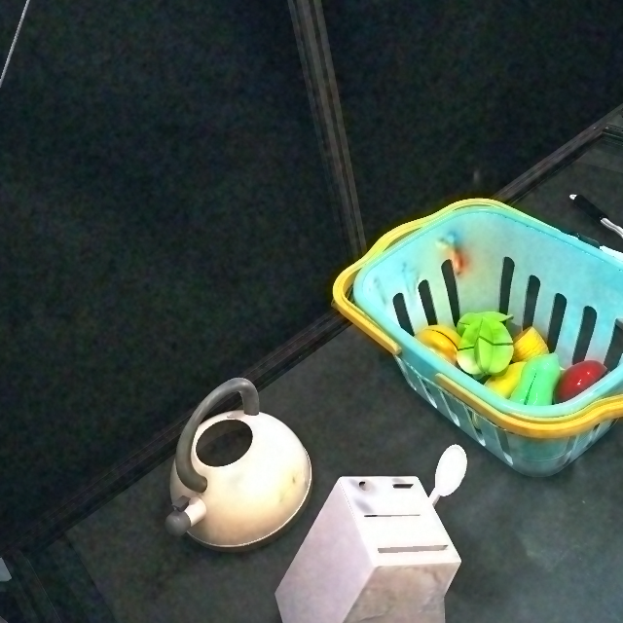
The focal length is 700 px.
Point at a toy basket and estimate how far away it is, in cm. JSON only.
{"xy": [582, 264], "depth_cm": 60.0}
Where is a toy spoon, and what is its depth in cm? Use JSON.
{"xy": [450, 467], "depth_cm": 47.0}
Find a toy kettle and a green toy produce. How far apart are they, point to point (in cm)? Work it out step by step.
Toy kettle: pixel (227, 482), depth ~ 56.8 cm
Green toy produce: pixel (484, 365), depth ~ 61.9 cm
Offset in the image plane ~ 24.0 cm
Depth offset = 61.9 - 56.8 = 5.1 cm
Distance = sqrt(offset in the image plane**2 + depth offset**2) = sqrt(24.0**2 + 5.1**2) = 24.5 cm
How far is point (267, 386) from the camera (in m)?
0.729
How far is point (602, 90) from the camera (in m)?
0.936
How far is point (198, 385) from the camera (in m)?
0.706
